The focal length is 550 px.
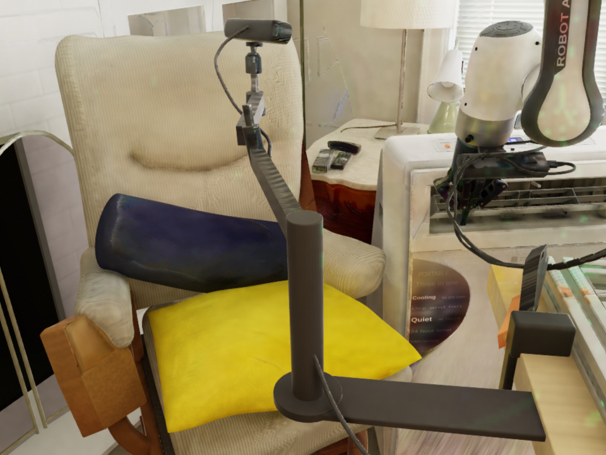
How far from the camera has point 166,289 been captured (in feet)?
4.321

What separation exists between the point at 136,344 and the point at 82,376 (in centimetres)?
33.3

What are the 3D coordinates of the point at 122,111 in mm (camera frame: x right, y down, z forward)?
(-406, -260, 1210)

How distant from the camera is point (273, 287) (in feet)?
3.602

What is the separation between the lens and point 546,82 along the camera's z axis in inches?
28.80

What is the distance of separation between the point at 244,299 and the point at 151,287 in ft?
1.181

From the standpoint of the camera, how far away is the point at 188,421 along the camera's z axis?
2.638 feet

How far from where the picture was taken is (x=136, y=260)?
1.096 m

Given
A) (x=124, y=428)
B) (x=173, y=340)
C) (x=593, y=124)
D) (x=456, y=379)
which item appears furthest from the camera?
(x=456, y=379)

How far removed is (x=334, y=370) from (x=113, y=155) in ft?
2.260

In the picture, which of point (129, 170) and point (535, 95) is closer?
point (535, 95)

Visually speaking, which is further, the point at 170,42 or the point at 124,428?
the point at 170,42

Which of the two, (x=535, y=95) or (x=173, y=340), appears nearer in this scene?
(x=535, y=95)

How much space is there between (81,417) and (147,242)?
349 millimetres

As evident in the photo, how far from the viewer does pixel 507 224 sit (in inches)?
43.67

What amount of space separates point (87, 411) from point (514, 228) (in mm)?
882

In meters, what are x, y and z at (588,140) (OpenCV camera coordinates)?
(0.558, -0.170, 1.108)

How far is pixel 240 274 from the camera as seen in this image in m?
1.158

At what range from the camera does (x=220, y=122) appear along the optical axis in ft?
4.274

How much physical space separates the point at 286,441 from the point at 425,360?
38.8 cm

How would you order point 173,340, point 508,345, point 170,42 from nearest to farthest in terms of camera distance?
point 508,345, point 173,340, point 170,42

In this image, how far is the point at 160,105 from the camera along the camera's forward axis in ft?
4.074

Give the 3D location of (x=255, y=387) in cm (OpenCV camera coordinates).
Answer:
(-7.5, 25.0, 85.5)
